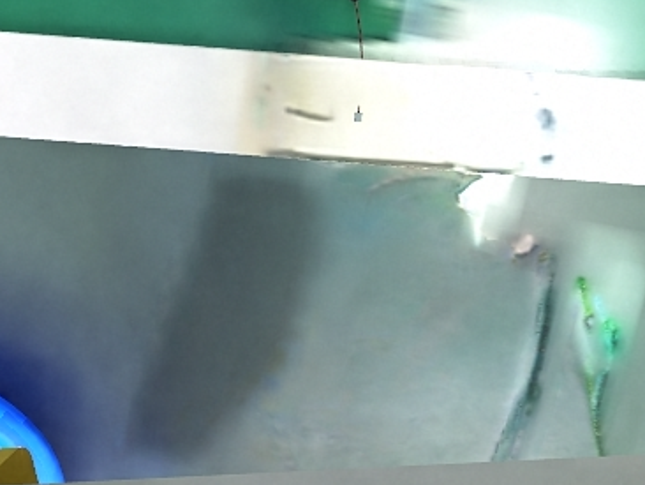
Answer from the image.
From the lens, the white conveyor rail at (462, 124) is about 9.9 inches away.
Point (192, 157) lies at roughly 10.3 inches from the camera.
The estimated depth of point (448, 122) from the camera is 9.9 inches.
